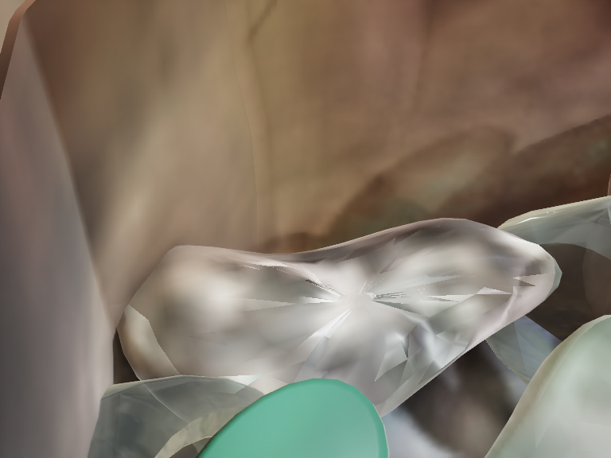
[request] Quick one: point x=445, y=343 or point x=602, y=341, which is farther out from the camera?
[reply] Point x=445, y=343.
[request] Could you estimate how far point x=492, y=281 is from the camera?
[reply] 14.5 cm.
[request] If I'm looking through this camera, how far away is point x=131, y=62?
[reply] 10.8 cm.
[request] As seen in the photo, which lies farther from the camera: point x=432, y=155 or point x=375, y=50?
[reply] Point x=432, y=155.
